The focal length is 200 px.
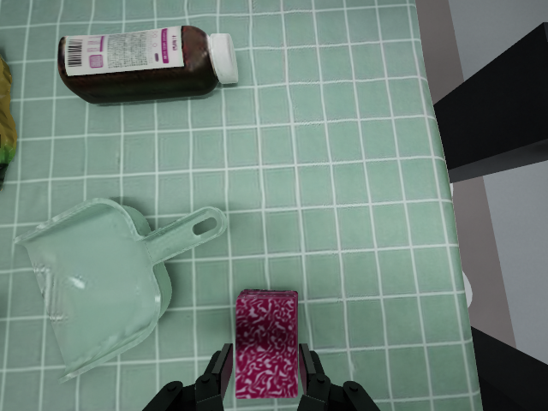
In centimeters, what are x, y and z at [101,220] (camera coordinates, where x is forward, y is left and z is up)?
(20.9, 18.1, -1.6)

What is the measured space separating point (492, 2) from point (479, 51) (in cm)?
29.8

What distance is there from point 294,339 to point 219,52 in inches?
10.96

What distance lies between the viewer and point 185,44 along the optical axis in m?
0.18

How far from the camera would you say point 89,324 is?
19.8cm

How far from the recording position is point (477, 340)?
1.431 ft

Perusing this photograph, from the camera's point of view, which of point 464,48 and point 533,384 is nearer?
point 533,384

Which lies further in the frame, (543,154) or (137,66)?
(543,154)

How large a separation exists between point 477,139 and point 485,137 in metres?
0.01

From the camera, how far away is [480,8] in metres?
1.03

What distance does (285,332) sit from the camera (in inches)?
7.33

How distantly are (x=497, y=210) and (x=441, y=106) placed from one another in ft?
3.00

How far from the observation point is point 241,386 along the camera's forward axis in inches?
7.14

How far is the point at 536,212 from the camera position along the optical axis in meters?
0.92

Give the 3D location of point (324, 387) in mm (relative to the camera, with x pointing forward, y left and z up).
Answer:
(119, -30, -109)

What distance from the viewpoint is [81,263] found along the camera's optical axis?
0.20 m

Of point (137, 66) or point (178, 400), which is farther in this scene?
point (137, 66)
